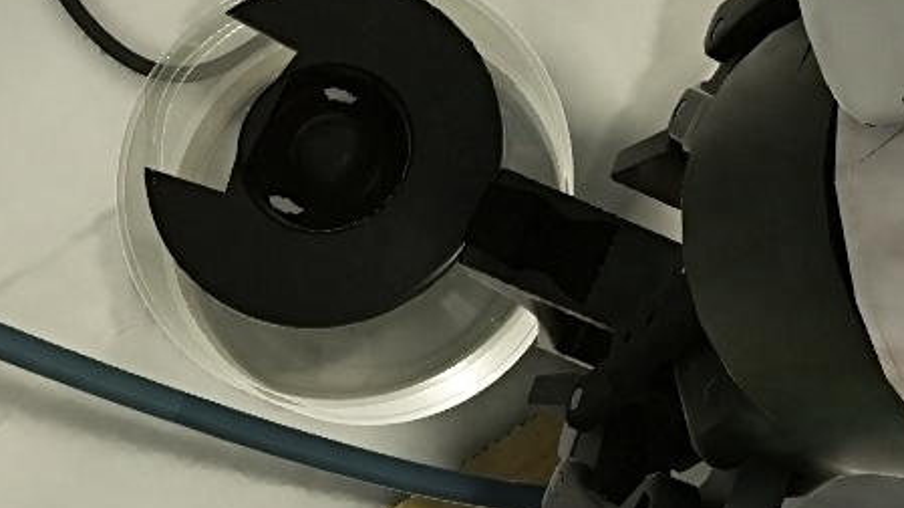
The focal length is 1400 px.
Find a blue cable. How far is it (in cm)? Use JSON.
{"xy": [3, 343], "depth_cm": 31.6}
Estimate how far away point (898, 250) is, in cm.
14.5
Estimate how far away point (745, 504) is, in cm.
22.7
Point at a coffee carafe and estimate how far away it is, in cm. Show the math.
Pixel: (323, 109)
Endpoints: (210, 8), (493, 380)
Span in the image = sqrt((493 - 210)^2 + (380 - 8)^2) = 467 px
Physical span ≈ 12.7 cm
Depth = focal length * physical span / span in the image = 1400 * 12.7 / 467 = 38.1 cm
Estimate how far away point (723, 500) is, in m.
0.23
